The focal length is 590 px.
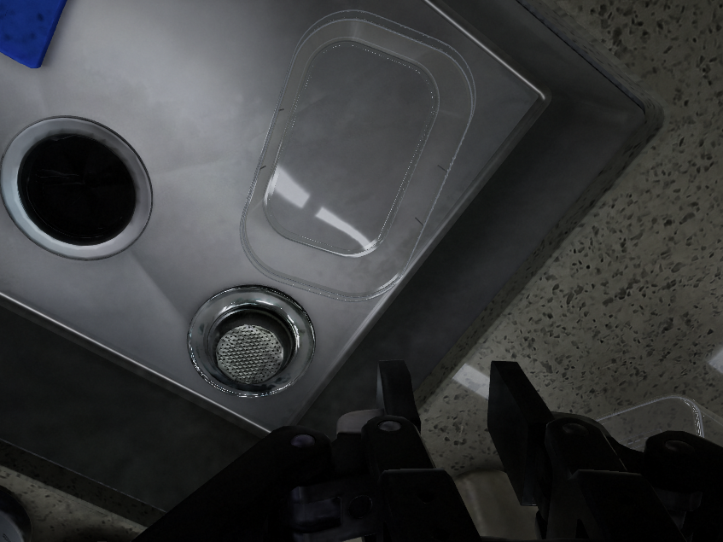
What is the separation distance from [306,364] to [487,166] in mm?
232

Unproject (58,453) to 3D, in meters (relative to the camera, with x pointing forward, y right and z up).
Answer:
(0.387, -0.204, -0.123)

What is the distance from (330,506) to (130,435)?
1.226 feet

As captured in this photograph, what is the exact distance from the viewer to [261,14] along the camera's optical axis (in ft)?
1.374

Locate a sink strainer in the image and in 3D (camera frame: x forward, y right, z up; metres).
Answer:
(257,347), at (0.494, -0.088, -0.065)

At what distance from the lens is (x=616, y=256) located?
1.146 ft

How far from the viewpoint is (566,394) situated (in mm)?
383

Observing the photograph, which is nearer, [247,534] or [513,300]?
[247,534]

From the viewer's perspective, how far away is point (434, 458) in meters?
0.392

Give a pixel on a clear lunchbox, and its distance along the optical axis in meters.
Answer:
(364, 123), 0.451 meters

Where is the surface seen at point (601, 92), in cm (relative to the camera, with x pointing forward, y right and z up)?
(36.0, 14.4, 10.7)

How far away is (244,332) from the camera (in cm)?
48.9

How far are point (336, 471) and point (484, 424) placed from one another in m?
0.288

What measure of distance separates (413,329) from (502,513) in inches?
5.65

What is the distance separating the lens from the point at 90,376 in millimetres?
467

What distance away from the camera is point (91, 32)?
41.3 centimetres

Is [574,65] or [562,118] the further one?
[562,118]

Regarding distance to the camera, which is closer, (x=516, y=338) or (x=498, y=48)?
(x=516, y=338)

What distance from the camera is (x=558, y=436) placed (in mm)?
122
